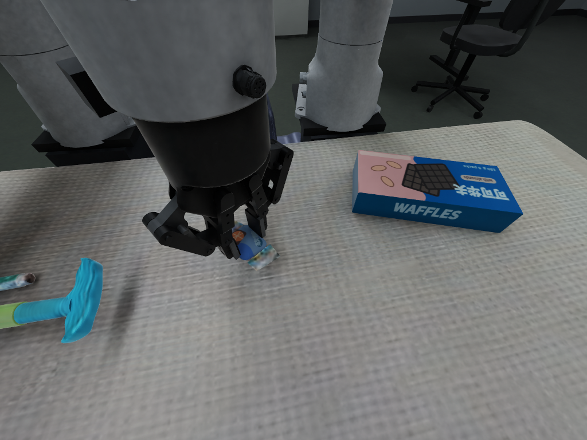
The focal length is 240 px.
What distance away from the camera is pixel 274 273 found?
295mm

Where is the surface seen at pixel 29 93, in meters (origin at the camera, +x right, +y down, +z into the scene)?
(-0.418, -0.200, 0.373)

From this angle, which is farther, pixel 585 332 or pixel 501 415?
pixel 585 332

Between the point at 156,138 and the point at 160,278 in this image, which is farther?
the point at 160,278

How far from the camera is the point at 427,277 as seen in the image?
0.293 metres

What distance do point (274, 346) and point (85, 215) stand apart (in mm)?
336

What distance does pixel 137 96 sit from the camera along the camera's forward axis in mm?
92

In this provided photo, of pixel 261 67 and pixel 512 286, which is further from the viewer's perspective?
pixel 512 286

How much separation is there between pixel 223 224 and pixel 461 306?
28.0 centimetres

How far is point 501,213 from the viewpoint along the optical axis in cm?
30.5

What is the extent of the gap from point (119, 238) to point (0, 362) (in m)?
0.157

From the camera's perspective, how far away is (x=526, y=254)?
1.030 feet

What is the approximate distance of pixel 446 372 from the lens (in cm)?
23.3

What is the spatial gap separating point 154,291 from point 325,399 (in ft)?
0.721

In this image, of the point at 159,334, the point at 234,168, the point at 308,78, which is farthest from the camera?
the point at 308,78

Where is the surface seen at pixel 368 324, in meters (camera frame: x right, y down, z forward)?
(0.082, 0.115, 0.259)

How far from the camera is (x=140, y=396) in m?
0.219

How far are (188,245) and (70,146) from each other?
0.438 m

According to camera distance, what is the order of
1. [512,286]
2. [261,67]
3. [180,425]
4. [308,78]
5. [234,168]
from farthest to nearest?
[308,78] > [512,286] > [180,425] > [234,168] > [261,67]

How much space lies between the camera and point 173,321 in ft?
0.850

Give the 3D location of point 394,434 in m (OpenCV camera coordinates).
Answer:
(0.088, 0.186, 0.204)

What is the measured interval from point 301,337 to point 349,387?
2.46 inches

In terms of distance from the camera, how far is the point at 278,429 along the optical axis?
205mm
